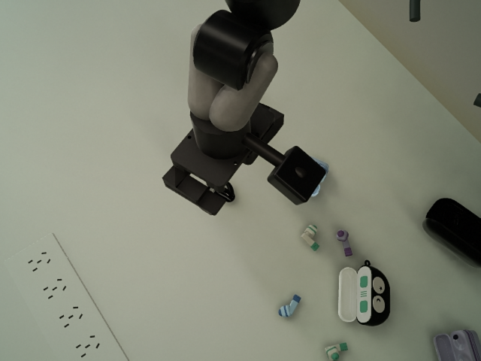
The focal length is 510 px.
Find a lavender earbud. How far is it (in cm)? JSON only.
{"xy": [343, 236], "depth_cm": 65.8}
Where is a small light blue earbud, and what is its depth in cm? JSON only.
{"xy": [294, 302], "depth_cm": 62.8}
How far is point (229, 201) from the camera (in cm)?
68.2
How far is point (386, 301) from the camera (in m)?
0.617
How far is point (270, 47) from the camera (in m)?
0.435
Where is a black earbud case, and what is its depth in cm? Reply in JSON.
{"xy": [464, 237], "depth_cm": 66.8}
